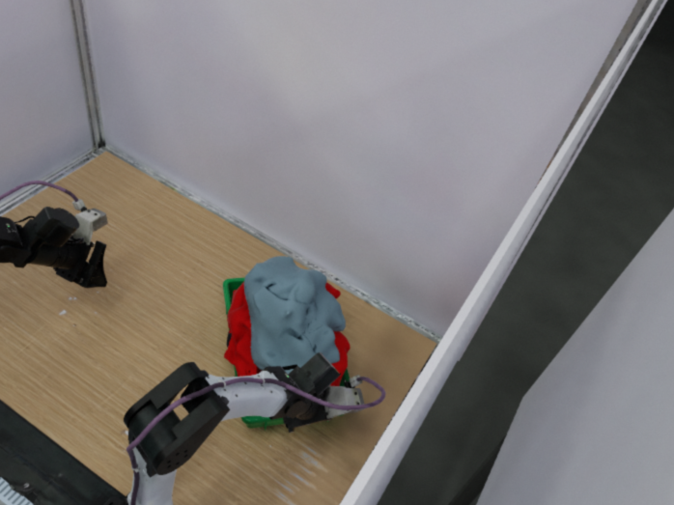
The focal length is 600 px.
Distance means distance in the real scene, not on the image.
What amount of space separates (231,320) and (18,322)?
0.491 meters

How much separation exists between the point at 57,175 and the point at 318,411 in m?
1.054

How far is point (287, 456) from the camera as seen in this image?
1.235 m

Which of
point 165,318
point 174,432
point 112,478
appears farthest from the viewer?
point 165,318

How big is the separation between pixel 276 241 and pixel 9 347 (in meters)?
0.692

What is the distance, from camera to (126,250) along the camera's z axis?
152.4 centimetres

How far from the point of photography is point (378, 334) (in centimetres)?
148.0

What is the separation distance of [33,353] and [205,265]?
0.444 m

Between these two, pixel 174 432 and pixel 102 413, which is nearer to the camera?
pixel 174 432

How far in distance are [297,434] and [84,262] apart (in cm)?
57.5

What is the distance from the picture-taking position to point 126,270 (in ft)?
4.863

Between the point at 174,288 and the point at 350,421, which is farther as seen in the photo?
the point at 174,288

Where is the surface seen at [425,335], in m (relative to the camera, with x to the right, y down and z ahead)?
(0.222, 0.209, 1.518)

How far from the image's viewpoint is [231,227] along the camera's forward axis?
64.54 inches

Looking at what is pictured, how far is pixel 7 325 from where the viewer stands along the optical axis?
1326 mm

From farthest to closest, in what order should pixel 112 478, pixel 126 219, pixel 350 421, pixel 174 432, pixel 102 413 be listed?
pixel 126 219, pixel 350 421, pixel 102 413, pixel 112 478, pixel 174 432

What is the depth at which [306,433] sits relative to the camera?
1276mm

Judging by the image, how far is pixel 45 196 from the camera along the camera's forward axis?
1.602m

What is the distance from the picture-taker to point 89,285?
1.275m

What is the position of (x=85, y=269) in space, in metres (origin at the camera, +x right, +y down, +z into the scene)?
(-0.529, 0.037, 1.254)

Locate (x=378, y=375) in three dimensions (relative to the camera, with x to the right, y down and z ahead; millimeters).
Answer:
(95, 286, 1402)

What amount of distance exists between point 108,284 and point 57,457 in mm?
433

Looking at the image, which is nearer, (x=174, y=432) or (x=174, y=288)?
(x=174, y=432)
